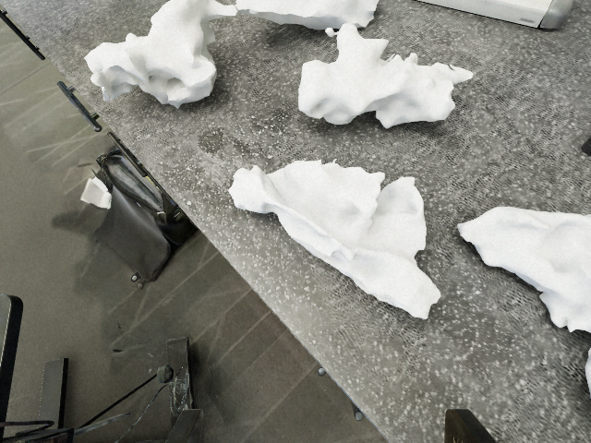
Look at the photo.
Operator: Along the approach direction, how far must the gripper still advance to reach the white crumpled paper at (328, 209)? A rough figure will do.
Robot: The white crumpled paper at (328, 209): 14 centimeters.
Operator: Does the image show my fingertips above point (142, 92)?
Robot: No.
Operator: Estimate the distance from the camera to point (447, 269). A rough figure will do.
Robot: 27 centimeters, roughly.
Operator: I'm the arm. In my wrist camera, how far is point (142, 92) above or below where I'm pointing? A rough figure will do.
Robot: Target offset 21 centimeters up.
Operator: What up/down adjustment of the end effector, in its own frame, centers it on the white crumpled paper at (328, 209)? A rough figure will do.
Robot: It's 7 centimeters up.
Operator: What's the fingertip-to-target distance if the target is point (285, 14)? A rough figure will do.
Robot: 38 centimeters, roughly.
